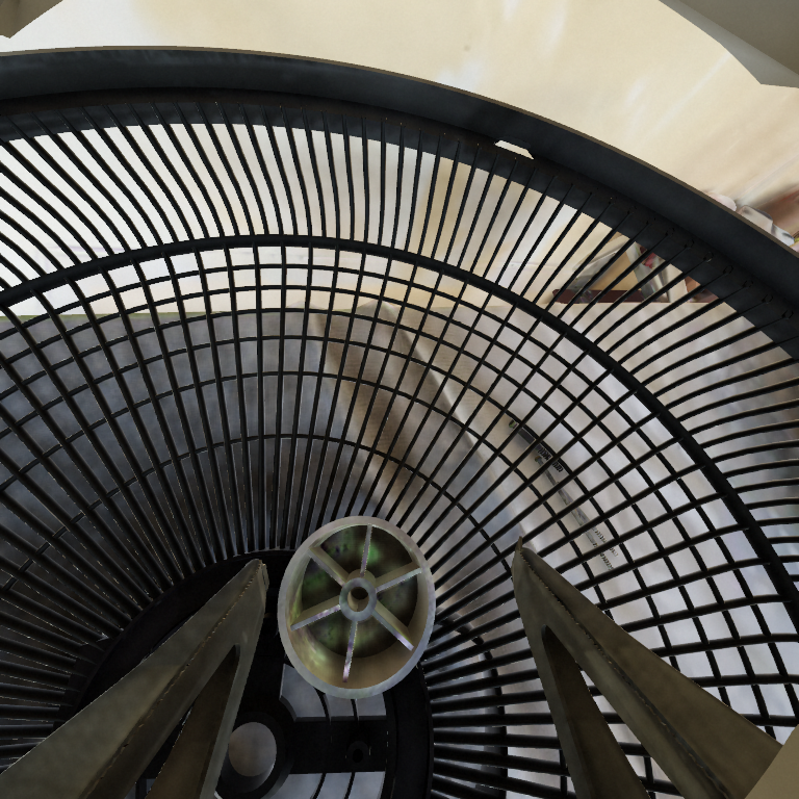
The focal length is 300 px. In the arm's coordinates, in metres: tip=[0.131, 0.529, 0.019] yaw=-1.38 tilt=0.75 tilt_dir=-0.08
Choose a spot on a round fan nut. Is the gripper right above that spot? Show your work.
Round fan nut: at (362, 580)
Going straight down, the gripper lands at: (375, 552)
Gap right in the picture ~ -0.007 m
Gap up in the picture ~ -0.006 m
Picture right, in the arm's axes = (cos(yaw), sin(yaw)) = (cos(-1.38), sin(-1.38)) = (0.190, -0.982)
Picture up, in the arm's axes = (-sin(yaw), cos(yaw)) = (0.982, 0.190)
Move = gap right * picture right + gap up * picture up = -0.007 * (0.190, -0.982) + (-0.006) * (0.982, 0.190) = (-0.007, 0.006) m
Target = tip + move = (0.131, 0.529) + (-0.007, 0.006) = (0.124, 0.535) m
Distance to move = sqrt((-0.007)**2 + 0.006**2) = 0.009 m
Lined up (within 0.02 m)? 0.009 < 0.02, so yes
